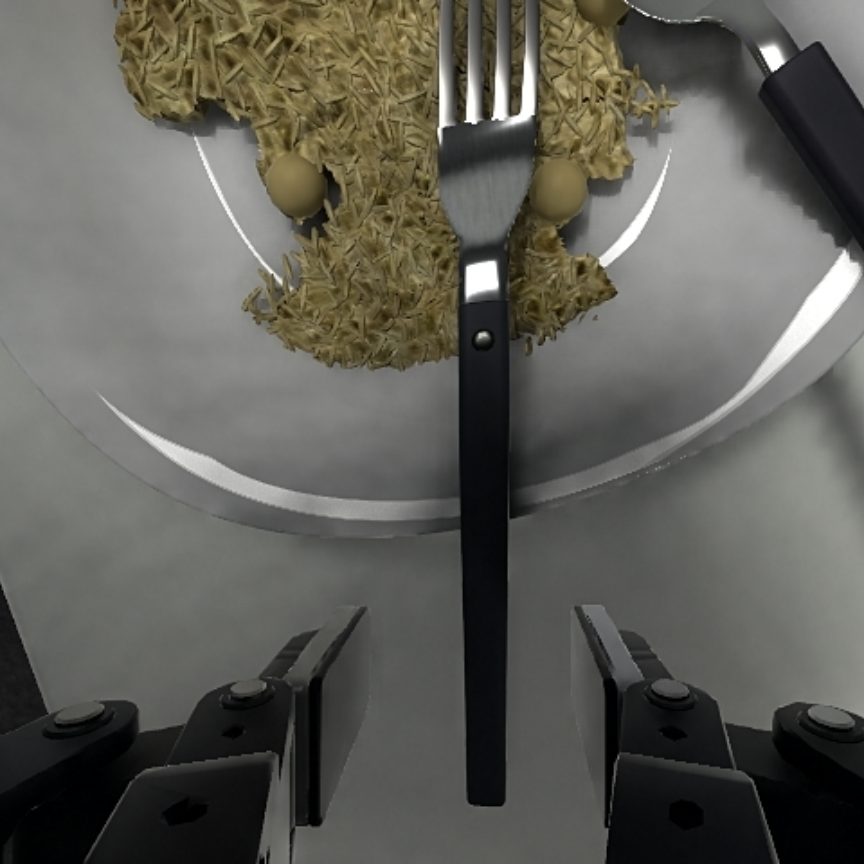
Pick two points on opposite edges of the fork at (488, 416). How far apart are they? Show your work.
Real span ≈ 15.4 cm
Edges: (488, 121), (488, 805)
Span in pixels = 805 − 121 = 684 px
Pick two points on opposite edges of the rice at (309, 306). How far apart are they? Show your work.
Real span ≈ 3.4 cm
Edges: (290, 350), (344, 228)
Span in pixels = √((344 − 290)² + (350 − 228)²) = 133 px
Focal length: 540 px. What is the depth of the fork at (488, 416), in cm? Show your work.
Distance from the camera = focal length × real span / span in pixels = 540 × 15.4 / 684 = 12.2 cm
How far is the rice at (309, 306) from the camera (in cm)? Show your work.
Distance from the camera = focal length × real span / span in pixels = 540 × 3.4 / 133 = 13.8 cm
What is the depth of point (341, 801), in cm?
19.4
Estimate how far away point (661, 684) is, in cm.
7.4
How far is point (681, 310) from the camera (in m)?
0.13
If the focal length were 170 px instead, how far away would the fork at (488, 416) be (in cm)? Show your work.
Distance from the camera = focal length × real span / span in pixels = 170 × 15.4 / 684 = 3.8 cm
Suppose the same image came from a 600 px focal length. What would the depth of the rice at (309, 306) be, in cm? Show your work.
Distance from the camera = focal length × real span / span in pixels = 600 × 3.4 / 133 = 15.3 cm
